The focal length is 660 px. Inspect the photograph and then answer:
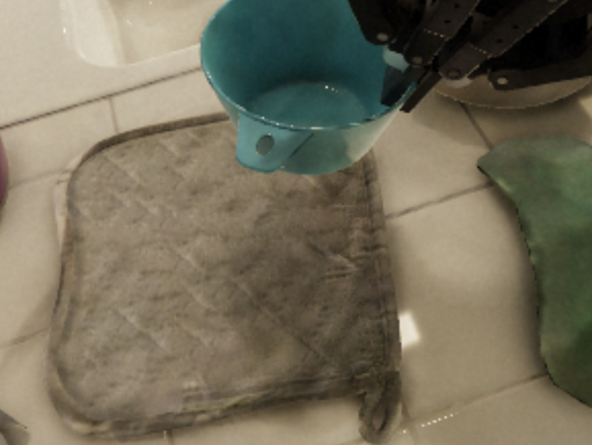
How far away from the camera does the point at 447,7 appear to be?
22.4 cm

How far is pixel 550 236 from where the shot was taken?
0.34m

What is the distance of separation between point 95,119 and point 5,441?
0.708 ft

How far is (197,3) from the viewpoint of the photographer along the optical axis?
2.705 feet

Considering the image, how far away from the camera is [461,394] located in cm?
32.7

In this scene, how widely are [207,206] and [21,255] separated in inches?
4.62

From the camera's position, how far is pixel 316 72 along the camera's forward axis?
34.7 centimetres

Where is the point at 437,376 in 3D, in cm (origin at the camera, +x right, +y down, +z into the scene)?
(7.0, 7.5, 33.3)

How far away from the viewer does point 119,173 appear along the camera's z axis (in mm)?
417

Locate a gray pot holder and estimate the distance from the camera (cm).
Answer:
[199,327], 35.4 cm

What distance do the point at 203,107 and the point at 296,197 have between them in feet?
0.36

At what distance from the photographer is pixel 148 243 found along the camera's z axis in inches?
15.21

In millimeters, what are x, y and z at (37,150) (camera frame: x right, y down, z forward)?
(-176, -50, 448)

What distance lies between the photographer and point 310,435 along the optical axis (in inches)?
12.81
